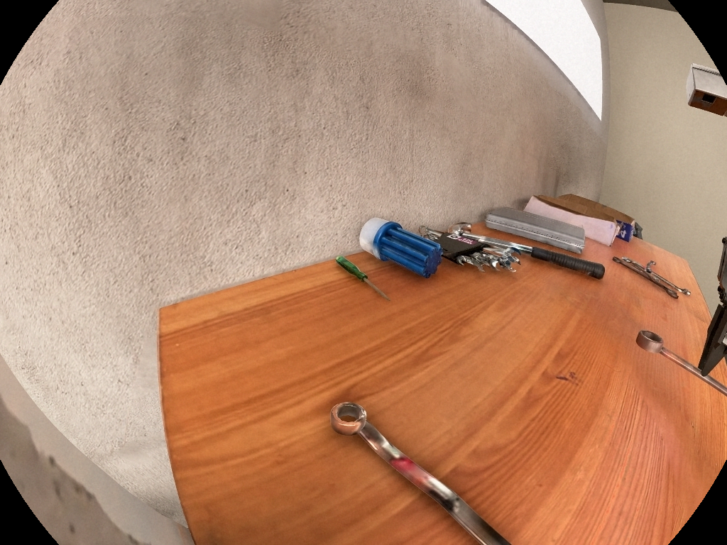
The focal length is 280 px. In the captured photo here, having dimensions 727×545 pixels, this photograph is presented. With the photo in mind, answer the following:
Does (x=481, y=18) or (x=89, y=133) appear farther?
(x=481, y=18)

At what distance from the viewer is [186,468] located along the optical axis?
0.128 meters

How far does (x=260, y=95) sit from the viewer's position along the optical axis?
11.26 inches

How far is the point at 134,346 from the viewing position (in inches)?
11.71

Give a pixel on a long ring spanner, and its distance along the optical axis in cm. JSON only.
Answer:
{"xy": [432, 487], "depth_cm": 12.4}

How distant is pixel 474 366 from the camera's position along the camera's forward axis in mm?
226

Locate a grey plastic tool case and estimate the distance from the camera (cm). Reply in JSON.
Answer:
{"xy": [526, 228], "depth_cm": 53.3}

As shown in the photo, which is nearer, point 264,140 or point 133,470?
point 264,140

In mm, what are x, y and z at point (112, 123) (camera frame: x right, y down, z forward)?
(-280, -167, 193)

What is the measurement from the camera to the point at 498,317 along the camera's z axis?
29.1 centimetres

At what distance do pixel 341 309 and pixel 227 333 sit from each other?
125 mm

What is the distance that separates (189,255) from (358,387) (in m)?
0.267

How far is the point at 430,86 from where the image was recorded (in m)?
0.423

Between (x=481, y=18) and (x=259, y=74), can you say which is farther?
(x=481, y=18)

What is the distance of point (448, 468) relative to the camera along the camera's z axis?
14.3 cm

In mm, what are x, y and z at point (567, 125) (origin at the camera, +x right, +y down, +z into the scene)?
(875, -628, 869)

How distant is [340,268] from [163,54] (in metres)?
0.372

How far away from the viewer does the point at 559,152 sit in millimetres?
883

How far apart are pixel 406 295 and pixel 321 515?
0.838 ft
